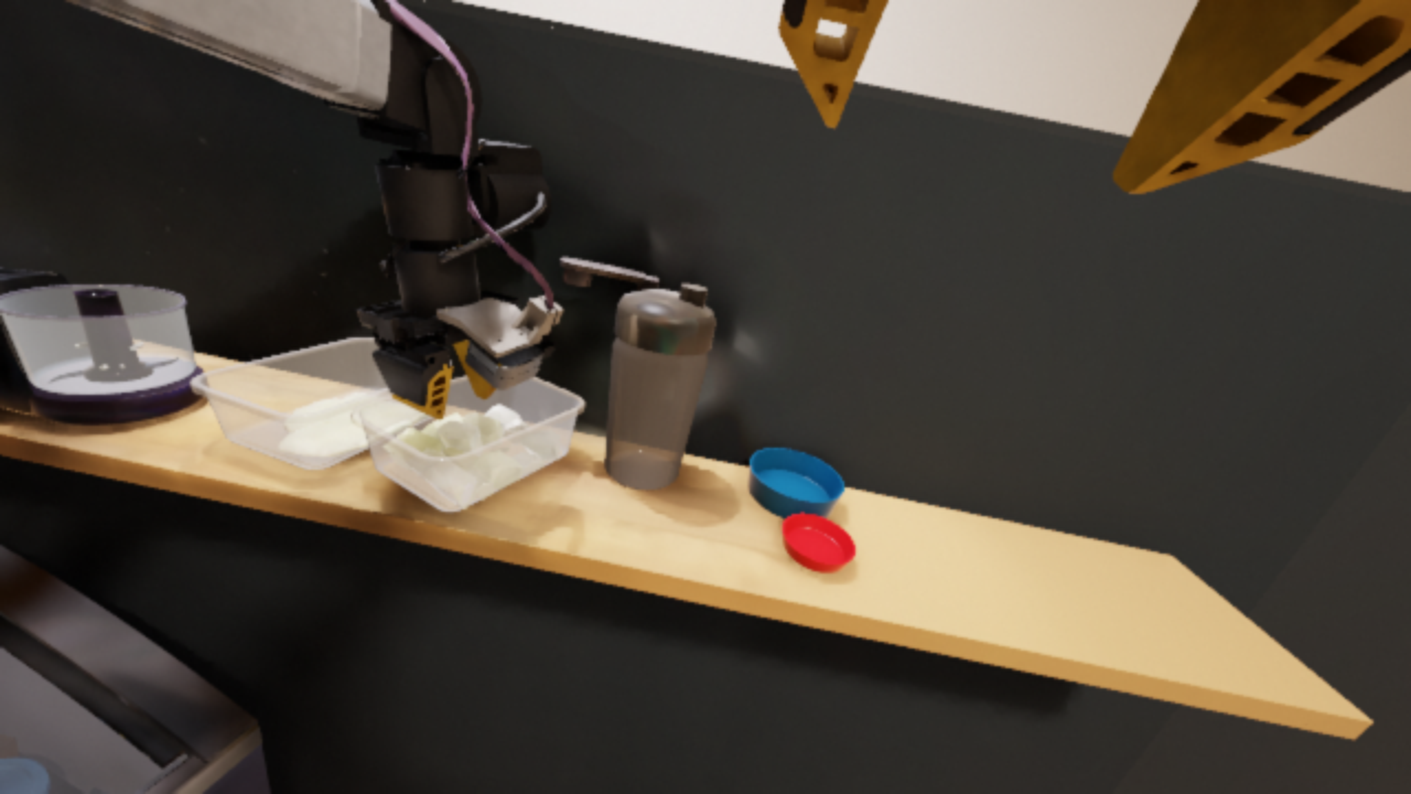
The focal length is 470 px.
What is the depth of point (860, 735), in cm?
68.7
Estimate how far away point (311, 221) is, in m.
0.50
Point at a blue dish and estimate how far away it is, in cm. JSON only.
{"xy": [783, 497], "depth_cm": 45.4}
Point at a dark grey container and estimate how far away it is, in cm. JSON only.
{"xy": [636, 431], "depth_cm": 43.2}
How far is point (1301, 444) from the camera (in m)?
0.50
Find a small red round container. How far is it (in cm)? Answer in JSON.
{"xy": [812, 545], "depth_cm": 43.4}
